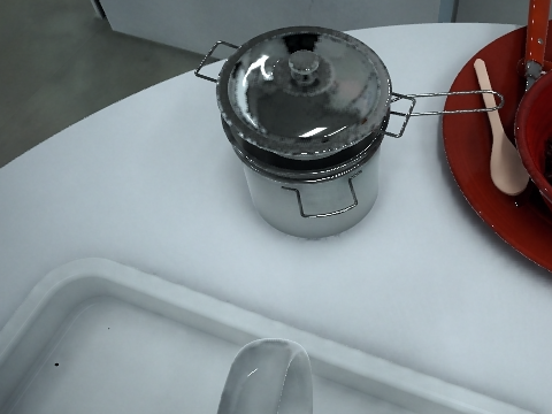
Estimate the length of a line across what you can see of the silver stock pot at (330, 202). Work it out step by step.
Physical size ~ 8.3 cm
Opposite edges: (250, 193), (379, 184)
Size in pixels = sqrt((379 - 250)**2 + (193 - 184)**2) = 129 px
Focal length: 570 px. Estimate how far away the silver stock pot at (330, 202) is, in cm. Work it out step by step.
Depth = focal length * physical size / size in pixels = 570 * 8.3 / 129 = 36.7 cm
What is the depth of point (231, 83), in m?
0.315
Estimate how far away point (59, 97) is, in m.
1.475
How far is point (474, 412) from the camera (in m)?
0.288
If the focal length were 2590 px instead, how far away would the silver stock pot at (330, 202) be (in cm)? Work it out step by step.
Depth = focal length * physical size / size in pixels = 2590 * 8.3 / 129 = 166.6 cm
